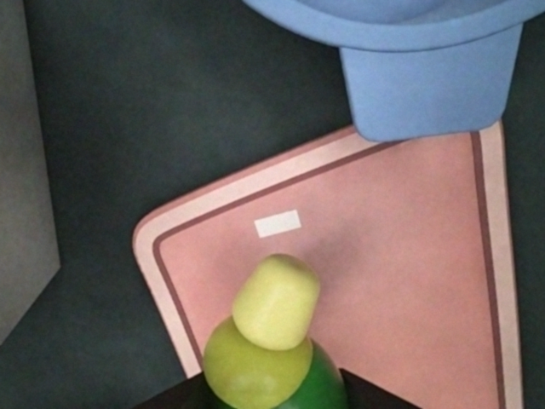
<question>Tell me the distance from the viewpoint to the surface at (226, 206). Tell me briefly.</question>
<answer>Around 13.0 cm.</answer>
<question>Tell me the distance from the viewpoint to the surface at (168, 346). Tell me briefly.</question>
<answer>Around 16.4 cm.</answer>
<question>Tell me the distance from the viewpoint to the surface at (246, 390). Tell me briefly.</question>
<answer>Around 8.0 cm.</answer>
<question>Tell me the distance from the viewpoint to the surface at (184, 394). Tell me briefly.</question>
<answer>Around 8.7 cm.</answer>
<question>Tell me the distance from the viewpoint to the surface at (6, 145). Tell me briefly.</question>
<answer>Around 11.7 cm.</answer>
